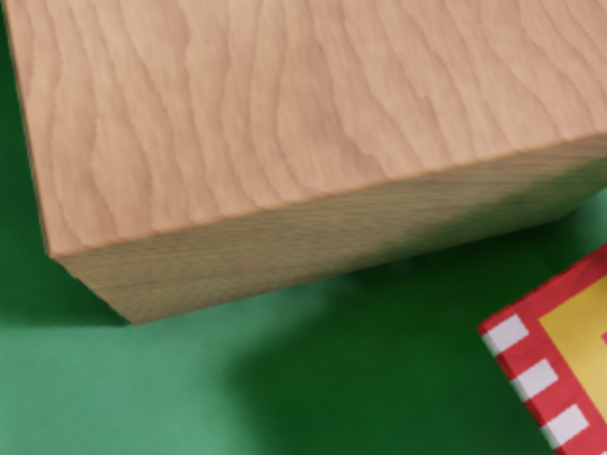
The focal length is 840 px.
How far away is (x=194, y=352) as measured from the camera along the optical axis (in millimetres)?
258

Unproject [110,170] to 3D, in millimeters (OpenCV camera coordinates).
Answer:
(-34, -10, 158)

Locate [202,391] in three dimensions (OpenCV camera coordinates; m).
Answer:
(-0.028, 0.047, 0.255)

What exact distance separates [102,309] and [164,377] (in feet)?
0.089

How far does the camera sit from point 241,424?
0.254 meters

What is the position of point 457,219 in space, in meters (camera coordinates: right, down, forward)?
(0.041, -0.002, 0.222)

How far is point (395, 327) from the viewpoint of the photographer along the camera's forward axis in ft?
0.861

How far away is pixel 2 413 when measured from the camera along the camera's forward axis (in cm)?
25.1

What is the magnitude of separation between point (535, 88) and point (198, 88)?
0.067 m

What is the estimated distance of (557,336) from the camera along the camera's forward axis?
0.177m

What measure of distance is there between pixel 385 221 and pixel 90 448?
112 millimetres

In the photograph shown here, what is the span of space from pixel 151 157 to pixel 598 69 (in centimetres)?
9.1

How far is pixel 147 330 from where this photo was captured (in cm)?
25.8

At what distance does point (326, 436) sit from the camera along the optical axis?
254mm

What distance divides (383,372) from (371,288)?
0.026m

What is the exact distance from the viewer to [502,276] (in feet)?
0.880

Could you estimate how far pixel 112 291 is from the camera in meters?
0.198
